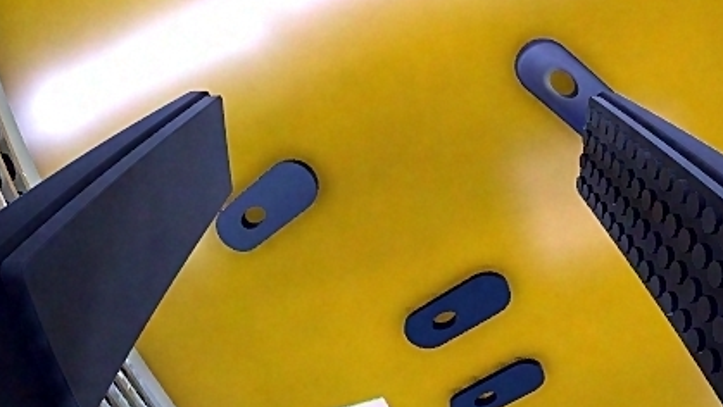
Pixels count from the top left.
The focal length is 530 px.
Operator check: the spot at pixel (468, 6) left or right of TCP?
Right.
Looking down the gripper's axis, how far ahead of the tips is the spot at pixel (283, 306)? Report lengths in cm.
10.6 cm.
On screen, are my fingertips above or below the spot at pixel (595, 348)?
Above.
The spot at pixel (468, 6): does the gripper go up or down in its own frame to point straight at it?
Up.
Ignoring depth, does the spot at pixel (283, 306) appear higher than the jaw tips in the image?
No.
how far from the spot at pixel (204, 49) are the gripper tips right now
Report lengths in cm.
13.7 cm.
